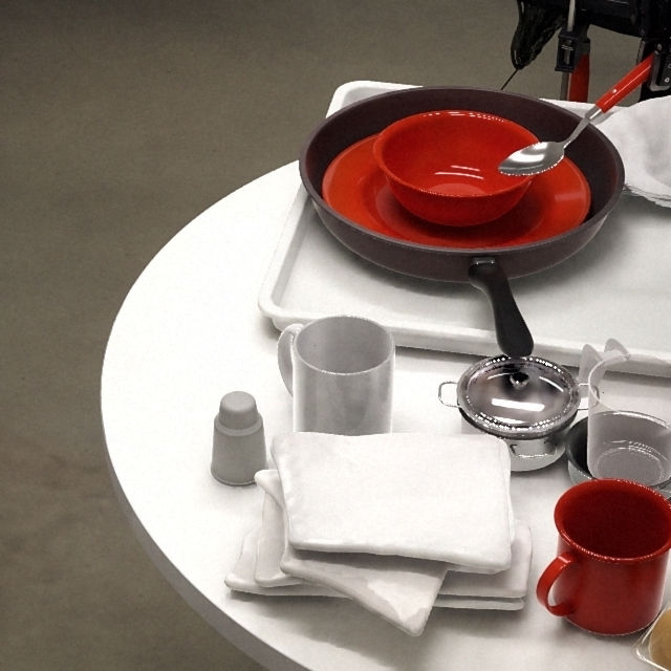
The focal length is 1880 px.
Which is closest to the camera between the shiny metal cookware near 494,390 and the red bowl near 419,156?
shiny metal cookware

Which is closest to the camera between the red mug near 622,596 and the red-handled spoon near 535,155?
red mug

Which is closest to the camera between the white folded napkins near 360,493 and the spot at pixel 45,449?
white folded napkins near 360,493

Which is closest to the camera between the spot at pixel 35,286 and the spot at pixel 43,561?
spot at pixel 43,561

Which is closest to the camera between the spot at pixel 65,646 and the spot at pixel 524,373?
spot at pixel 524,373

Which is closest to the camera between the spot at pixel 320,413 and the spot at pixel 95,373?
spot at pixel 320,413

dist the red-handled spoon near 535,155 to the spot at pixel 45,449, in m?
1.17

